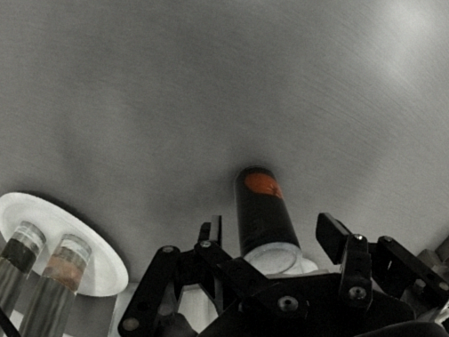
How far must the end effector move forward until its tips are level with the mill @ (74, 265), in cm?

3.8 centimeters

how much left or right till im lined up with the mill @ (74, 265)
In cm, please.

Left: 21.6 centimeters

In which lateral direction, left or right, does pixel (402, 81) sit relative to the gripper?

Right

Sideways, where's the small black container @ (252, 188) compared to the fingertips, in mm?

Left: 11 millimeters

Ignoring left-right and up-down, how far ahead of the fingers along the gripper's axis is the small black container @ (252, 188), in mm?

16 millimeters

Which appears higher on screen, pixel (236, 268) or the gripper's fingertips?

The gripper's fingertips

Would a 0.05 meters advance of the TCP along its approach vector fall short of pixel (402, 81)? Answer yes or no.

No

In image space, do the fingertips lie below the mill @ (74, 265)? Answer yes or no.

No

